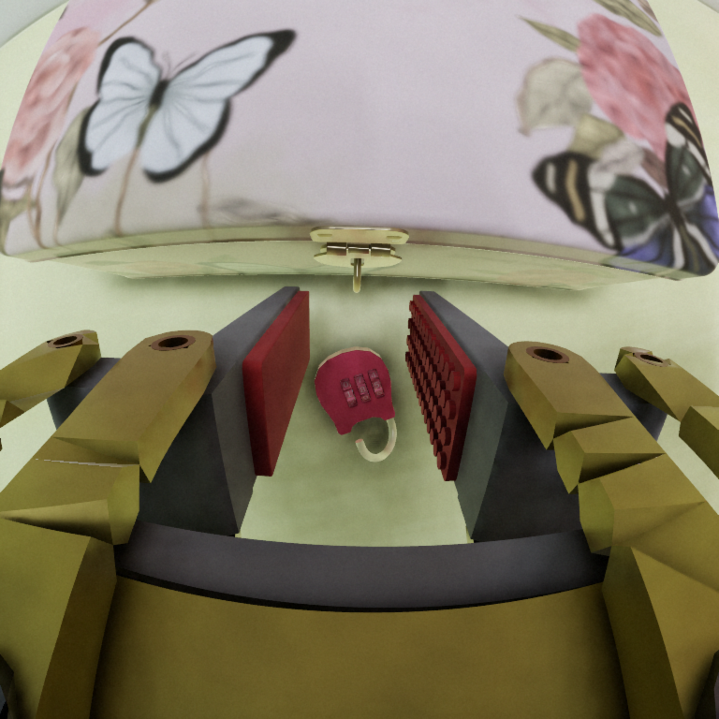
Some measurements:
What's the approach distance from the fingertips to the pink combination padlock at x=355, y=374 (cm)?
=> The approach-axis offset between the TCP and the pink combination padlock at x=355, y=374 is 3.3 centimeters.
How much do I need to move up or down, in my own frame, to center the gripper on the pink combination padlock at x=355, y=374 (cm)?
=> In the eye-in-hand camera, the up/down gap between the gripper's aim and the pink combination padlock at x=355, y=374 is 2.9 centimeters down.
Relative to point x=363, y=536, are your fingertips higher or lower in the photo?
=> In the photo, the fingertips appear higher than point x=363, y=536.
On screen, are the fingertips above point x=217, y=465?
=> Yes.
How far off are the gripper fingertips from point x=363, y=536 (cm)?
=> The distance from the fingertips to point x=363, y=536 is 11.3 centimeters.
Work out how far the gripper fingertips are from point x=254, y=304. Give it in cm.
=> Distance from the claw tips to point x=254, y=304 is estimated at 7.0 centimeters.
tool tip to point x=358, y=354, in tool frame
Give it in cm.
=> To land the fingertips on point x=358, y=354, translate the gripper 0.0 centimeters to the left, 2.1 centimeters down and 3.5 centimeters forward.
